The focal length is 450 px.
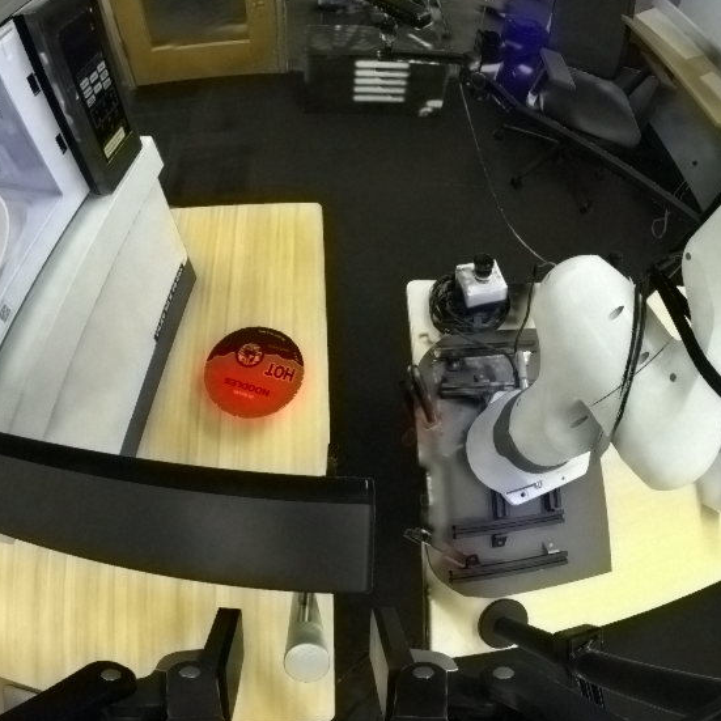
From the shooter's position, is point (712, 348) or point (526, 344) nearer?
point (712, 348)

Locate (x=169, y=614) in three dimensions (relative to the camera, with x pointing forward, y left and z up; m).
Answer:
(0.548, 0.265, -0.381)

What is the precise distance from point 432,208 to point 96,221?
5.523ft

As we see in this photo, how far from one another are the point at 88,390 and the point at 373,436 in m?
1.11

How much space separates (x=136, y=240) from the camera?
52.1cm

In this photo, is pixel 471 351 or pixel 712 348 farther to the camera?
pixel 471 351

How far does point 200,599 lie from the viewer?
56.3 cm

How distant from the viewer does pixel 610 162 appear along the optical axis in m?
0.61

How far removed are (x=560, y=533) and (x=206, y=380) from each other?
62.2cm

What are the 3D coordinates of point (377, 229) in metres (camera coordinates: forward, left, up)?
(1.827, -0.077, 0.545)

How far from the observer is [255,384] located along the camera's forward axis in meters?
0.62

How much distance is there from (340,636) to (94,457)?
140.5 cm

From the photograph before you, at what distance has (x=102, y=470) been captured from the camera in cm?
10.7

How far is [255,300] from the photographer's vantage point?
29.77 inches

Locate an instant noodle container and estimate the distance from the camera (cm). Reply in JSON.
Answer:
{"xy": [238, 384], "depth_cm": 61.4}

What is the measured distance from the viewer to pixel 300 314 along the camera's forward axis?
753 mm

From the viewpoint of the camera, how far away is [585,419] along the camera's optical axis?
46.8cm

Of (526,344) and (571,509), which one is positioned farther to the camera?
(526,344)
